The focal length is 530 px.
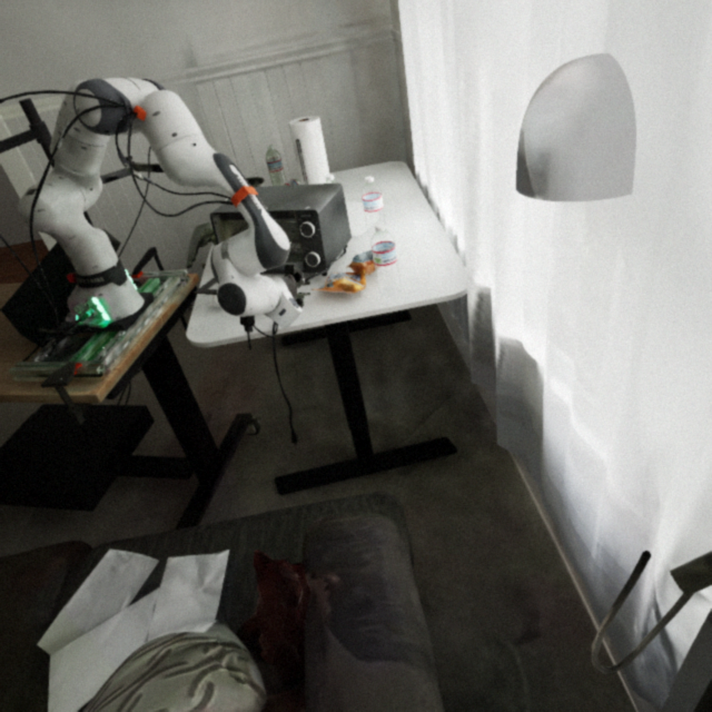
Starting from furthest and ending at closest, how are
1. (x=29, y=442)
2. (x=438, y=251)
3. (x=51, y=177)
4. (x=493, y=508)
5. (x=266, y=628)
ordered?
(x=29, y=442) → (x=493, y=508) → (x=438, y=251) → (x=51, y=177) → (x=266, y=628)

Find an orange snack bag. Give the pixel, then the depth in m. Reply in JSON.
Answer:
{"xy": [342, 283], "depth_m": 1.454}

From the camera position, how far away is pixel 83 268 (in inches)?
54.55

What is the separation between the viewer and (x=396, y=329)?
103.55 inches

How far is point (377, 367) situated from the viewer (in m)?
2.416

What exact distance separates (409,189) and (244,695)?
1.724m

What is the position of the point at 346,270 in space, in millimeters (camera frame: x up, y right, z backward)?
(255, -28, -1602)

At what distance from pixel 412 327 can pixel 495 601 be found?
140.5 centimetres

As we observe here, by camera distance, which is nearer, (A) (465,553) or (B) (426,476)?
(A) (465,553)

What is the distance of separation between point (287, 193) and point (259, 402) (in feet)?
3.402

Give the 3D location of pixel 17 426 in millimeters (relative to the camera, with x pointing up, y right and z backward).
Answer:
(-332, -1592, -2511)

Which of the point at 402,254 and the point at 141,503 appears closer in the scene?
the point at 402,254

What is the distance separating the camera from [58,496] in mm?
1808

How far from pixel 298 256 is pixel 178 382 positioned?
548 millimetres

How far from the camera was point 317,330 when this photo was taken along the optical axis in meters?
2.684

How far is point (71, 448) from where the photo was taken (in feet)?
6.469

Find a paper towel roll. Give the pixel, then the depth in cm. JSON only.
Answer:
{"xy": [307, 134], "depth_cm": 197.4}

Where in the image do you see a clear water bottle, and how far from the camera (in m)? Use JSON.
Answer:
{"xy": [384, 268], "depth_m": 1.381}

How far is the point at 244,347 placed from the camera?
2.729m

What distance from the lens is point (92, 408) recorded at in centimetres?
215.0
